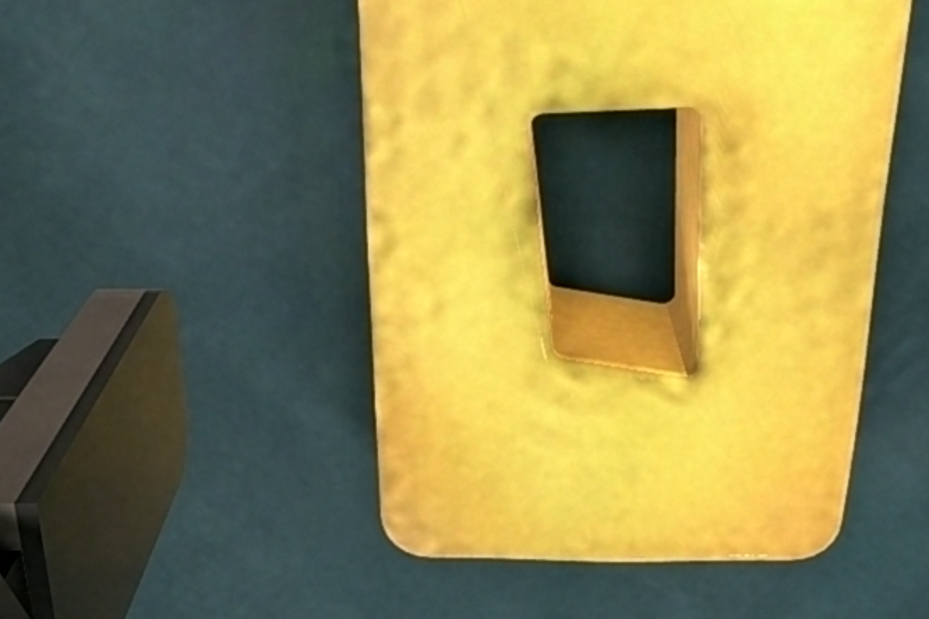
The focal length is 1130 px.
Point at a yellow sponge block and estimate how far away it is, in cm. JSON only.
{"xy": [494, 379], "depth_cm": 16.2}
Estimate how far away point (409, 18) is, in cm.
14.5
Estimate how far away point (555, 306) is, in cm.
17.6
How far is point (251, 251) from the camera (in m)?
0.18
